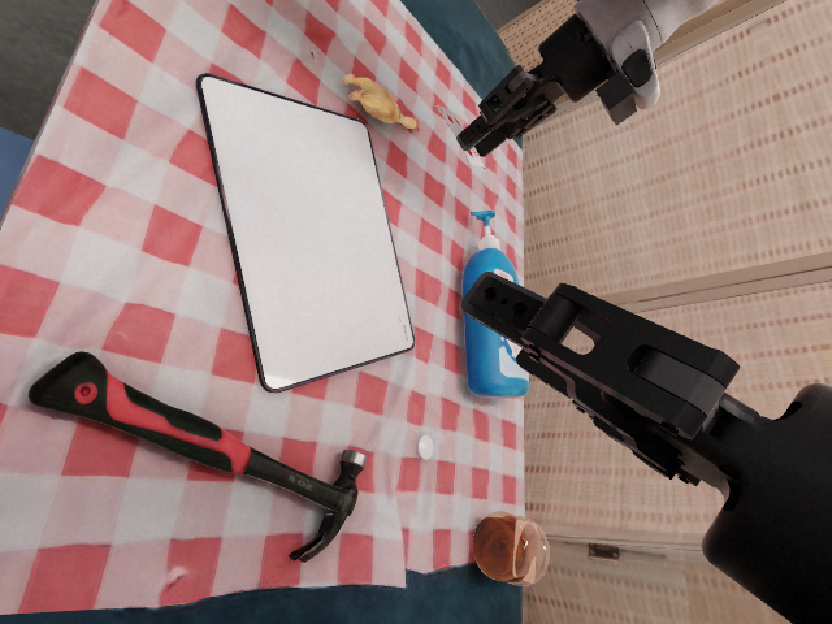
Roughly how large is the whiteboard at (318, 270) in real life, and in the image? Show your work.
Real size ≈ 30.7 cm
Edges: (280, 95), (340, 372)
Size in the image = √((340 - 280)² + (372 - 95)²) = 283 px
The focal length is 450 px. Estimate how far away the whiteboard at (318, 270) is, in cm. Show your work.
Depth = focal length · real size / size in the image = 450 · 30.7 / 283 = 48.8 cm
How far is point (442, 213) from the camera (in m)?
0.701
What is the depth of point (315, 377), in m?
0.455
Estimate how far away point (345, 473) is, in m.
0.446
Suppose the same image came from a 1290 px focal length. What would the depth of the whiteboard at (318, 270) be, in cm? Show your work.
Depth = focal length · real size / size in the image = 1290 · 30.7 / 283 = 139.9 cm
